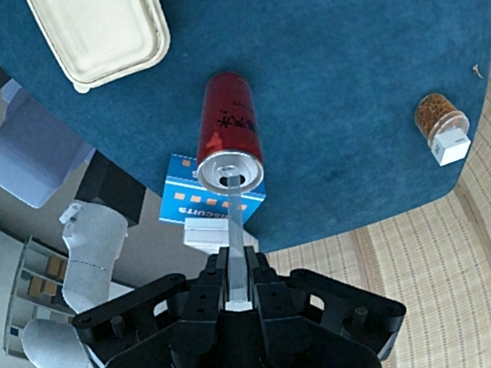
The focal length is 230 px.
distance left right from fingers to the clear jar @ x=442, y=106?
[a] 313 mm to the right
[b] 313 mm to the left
a
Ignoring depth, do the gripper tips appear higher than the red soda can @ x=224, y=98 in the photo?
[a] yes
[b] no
b
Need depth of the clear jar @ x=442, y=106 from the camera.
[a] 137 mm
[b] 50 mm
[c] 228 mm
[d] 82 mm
c
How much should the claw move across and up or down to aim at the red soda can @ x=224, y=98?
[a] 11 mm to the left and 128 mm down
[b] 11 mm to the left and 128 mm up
b
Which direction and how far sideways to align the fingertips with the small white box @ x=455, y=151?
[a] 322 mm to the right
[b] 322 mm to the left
a
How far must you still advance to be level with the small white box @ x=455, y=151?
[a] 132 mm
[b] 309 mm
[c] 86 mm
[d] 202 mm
c
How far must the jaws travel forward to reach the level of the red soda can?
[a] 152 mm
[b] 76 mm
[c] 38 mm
b
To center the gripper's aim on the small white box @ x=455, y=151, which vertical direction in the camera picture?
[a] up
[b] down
a
